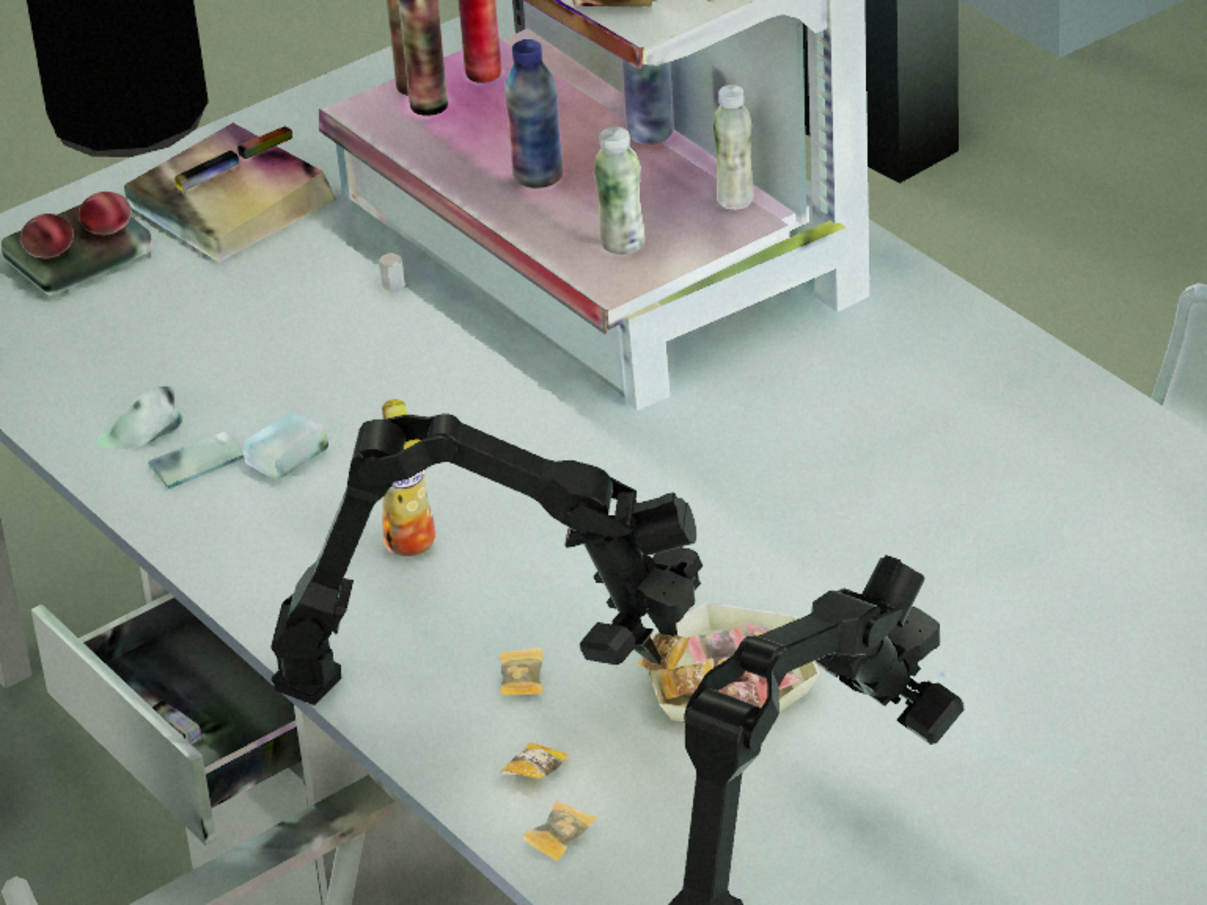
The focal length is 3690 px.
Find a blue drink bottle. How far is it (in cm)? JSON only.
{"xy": [527, 153], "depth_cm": 509.8}
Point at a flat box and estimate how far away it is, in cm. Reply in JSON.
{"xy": [272, 205], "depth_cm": 538.2}
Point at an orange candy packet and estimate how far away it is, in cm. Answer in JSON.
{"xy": [520, 671], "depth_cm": 453.5}
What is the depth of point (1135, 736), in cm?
441.3
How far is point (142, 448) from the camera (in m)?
5.00
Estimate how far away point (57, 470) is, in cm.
496.8
